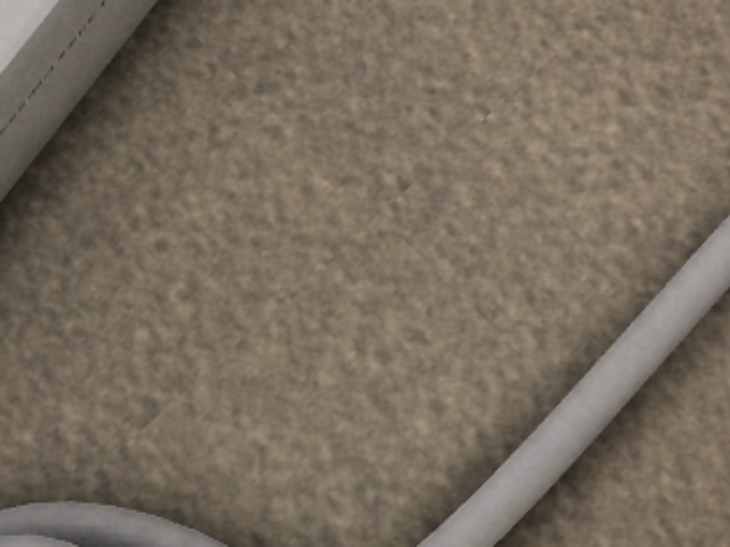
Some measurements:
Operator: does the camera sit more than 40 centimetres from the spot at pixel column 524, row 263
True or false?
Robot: False
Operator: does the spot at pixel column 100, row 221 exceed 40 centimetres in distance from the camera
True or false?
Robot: False
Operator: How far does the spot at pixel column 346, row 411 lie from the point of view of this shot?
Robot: Approx. 23.7 centimetres
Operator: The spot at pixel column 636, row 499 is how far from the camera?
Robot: Approx. 22.8 centimetres
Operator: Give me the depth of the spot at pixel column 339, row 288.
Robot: Approx. 24.4 centimetres
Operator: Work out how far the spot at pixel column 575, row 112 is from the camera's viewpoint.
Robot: Approx. 25.0 centimetres
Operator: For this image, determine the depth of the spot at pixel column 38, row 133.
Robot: Approx. 25.1 centimetres
